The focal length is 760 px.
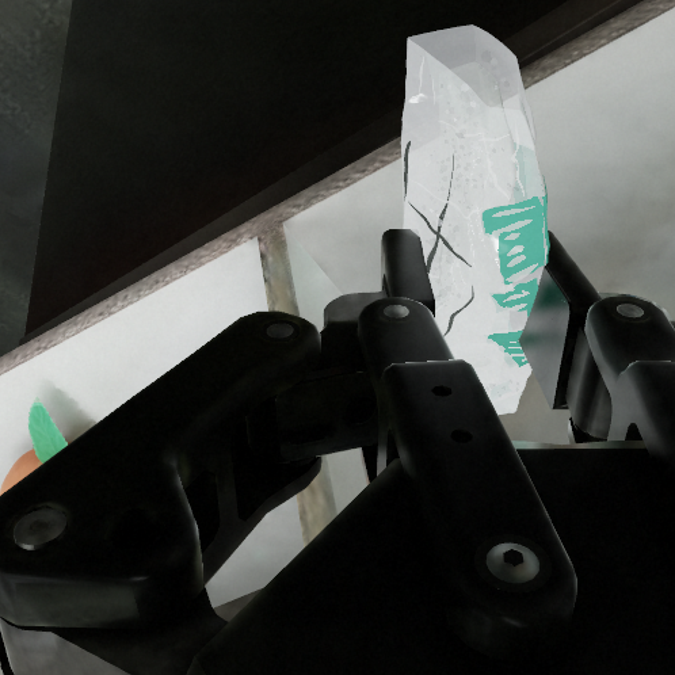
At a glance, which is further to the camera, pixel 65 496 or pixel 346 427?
pixel 346 427

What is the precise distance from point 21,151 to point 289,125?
2.064ft

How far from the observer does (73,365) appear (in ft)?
1.19

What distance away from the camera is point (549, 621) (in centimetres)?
6.4

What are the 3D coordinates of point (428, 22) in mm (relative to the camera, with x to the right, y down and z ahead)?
(42, -144, 345)

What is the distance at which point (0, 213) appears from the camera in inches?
36.87

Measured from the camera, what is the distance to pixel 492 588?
6.5 centimetres

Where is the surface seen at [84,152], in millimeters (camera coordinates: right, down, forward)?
(-156, -114, 467)

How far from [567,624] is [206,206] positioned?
12.65 inches

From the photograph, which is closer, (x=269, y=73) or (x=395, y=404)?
(x=395, y=404)

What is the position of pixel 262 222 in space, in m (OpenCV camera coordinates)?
(-0.032, -0.049, 0.325)

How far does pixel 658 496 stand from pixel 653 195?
291mm

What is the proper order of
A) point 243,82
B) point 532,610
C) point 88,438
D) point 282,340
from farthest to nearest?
point 243,82 > point 282,340 > point 88,438 > point 532,610

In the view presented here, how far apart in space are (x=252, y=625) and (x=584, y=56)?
27.0 cm

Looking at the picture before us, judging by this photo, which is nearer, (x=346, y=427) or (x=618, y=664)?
(x=618, y=664)

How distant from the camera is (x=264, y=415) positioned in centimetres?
11.5

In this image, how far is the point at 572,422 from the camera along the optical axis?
13.2 cm

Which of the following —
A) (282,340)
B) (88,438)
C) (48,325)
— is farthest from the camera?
(48,325)

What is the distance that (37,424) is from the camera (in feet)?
1.17

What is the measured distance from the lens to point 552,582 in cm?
6.6

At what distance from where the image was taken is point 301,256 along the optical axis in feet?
1.05

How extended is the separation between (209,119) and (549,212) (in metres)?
0.19

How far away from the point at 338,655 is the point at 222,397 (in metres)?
0.04
